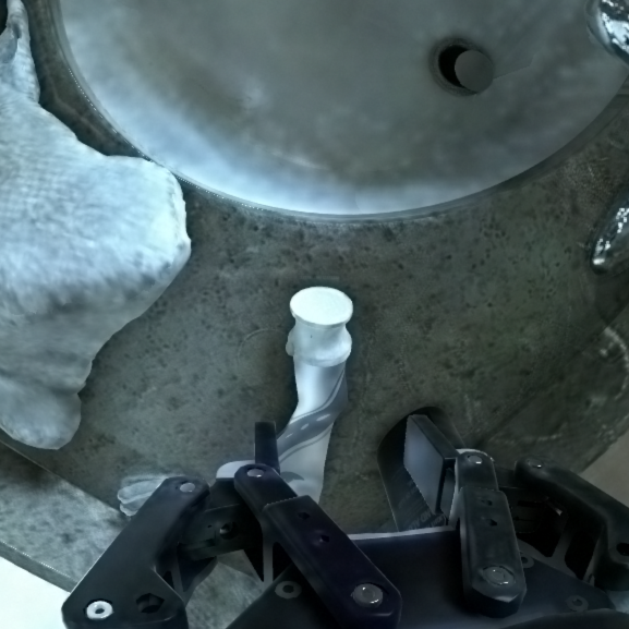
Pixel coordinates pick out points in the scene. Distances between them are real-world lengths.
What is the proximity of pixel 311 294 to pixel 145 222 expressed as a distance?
9.2cm

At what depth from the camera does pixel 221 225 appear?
9.23 inches

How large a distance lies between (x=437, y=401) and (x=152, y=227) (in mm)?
205

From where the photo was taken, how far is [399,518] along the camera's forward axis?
23.8cm

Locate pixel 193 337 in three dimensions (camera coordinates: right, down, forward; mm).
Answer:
(-69, 12, 256)

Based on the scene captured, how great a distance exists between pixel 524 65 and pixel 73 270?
0.386 metres

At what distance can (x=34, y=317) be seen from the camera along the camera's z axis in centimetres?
17.8

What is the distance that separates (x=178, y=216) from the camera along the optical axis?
200mm

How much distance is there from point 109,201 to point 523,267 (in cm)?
22.8

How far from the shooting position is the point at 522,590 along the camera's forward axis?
66 millimetres

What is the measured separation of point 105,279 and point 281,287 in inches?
3.88

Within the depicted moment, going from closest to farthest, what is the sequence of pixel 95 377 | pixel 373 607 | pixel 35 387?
pixel 373 607, pixel 35 387, pixel 95 377

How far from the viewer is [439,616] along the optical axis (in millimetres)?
68

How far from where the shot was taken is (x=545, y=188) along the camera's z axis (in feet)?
0.796

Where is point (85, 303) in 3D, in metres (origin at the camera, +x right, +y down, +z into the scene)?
(-0.100, -0.008, 0.185)

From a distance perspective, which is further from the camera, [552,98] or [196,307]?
[552,98]

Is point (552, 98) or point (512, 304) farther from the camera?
point (552, 98)

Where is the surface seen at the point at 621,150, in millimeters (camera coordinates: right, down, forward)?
(194, -111, 236)

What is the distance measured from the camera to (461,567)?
0.267 feet

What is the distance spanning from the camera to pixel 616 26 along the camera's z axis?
0.148 meters

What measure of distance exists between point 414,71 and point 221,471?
0.355m

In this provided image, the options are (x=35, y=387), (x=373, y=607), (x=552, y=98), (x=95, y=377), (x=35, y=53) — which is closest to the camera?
(x=373, y=607)

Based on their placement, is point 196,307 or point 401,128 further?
point 401,128
